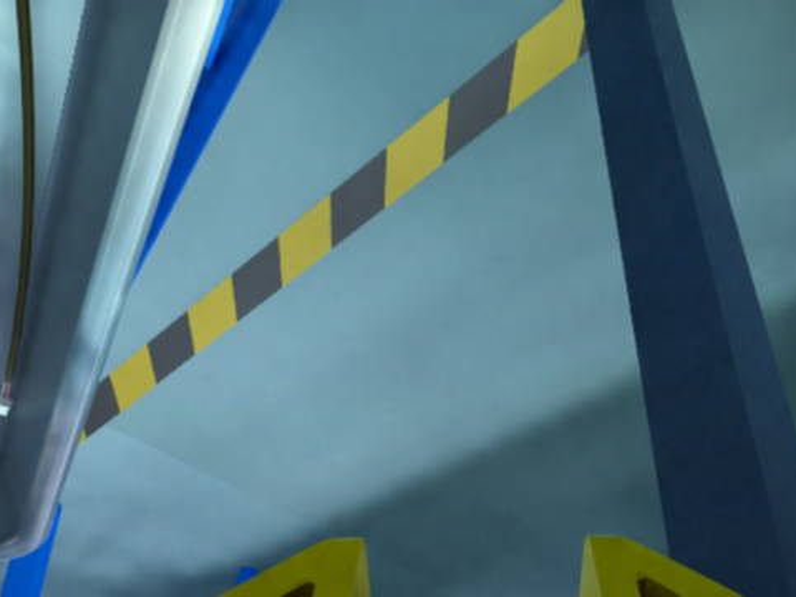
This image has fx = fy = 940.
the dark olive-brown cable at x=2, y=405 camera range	0.37 metres
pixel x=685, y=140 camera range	0.47 metres
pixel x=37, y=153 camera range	0.28 metres
